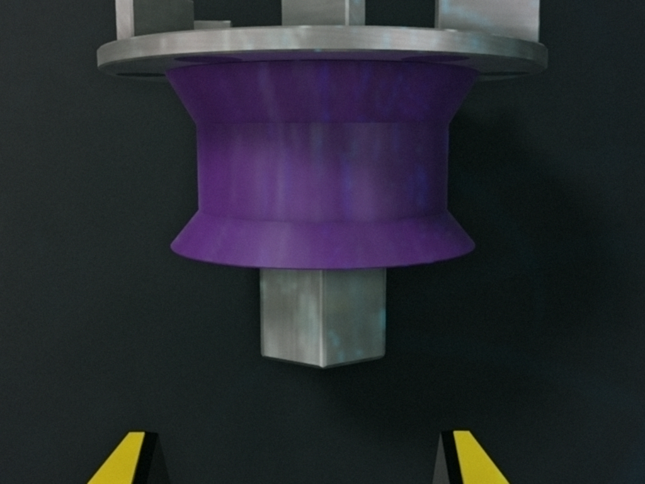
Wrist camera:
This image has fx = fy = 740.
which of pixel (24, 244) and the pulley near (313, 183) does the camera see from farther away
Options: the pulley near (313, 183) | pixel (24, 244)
pixel (24, 244)
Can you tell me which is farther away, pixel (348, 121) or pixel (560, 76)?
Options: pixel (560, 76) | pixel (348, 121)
pixel (560, 76)
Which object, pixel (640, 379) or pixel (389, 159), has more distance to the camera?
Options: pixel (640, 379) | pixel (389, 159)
pixel (640, 379)
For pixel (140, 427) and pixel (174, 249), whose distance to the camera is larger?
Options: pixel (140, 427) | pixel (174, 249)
pixel (140, 427)
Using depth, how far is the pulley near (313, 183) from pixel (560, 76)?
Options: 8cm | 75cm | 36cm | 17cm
8cm
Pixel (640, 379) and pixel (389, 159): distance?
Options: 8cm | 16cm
8cm
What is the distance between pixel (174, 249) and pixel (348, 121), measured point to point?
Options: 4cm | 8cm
4cm
